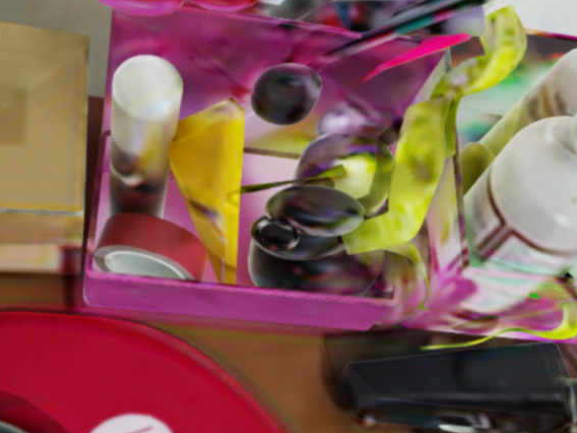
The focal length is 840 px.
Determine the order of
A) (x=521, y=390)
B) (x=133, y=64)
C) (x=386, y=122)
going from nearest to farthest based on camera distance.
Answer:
(x=133, y=64) → (x=386, y=122) → (x=521, y=390)

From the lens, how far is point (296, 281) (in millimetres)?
290

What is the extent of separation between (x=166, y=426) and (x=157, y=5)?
14.0cm

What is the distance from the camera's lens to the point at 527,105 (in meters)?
0.313

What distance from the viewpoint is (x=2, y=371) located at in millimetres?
280

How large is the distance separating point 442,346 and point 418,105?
0.089 m

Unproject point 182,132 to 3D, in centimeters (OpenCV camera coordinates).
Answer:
(-3.2, -2.6, 25.5)

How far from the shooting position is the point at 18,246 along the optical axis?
0.910 ft

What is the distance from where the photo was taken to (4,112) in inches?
10.45

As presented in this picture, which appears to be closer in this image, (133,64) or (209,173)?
(133,64)

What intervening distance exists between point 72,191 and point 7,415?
79mm

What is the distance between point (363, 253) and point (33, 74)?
0.126 meters

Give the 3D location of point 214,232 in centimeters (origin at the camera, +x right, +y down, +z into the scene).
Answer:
(-2.6, 0.6, 29.5)

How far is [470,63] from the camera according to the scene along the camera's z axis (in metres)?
0.291

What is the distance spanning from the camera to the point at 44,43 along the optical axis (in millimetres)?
280

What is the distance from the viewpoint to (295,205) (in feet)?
0.822

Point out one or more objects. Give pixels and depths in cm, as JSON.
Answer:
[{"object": "yellow sticky notes", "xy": [204, 180], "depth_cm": 27.3}, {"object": "black stapler", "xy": [495, 388], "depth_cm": 30.6}]

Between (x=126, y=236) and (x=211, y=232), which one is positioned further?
(x=211, y=232)
